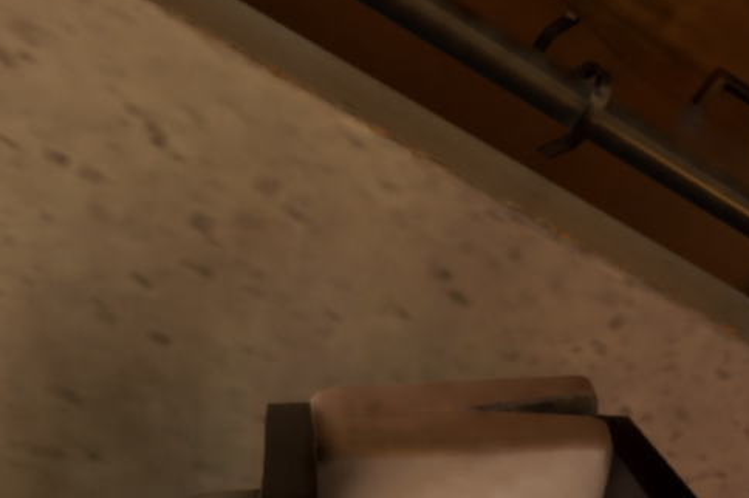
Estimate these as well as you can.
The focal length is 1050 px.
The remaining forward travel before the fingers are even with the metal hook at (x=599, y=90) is 12.0 centimeters.
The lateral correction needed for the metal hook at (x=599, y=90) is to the right.
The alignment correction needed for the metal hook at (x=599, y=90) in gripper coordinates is 5.8 centimeters right and 4.9 centimeters up.
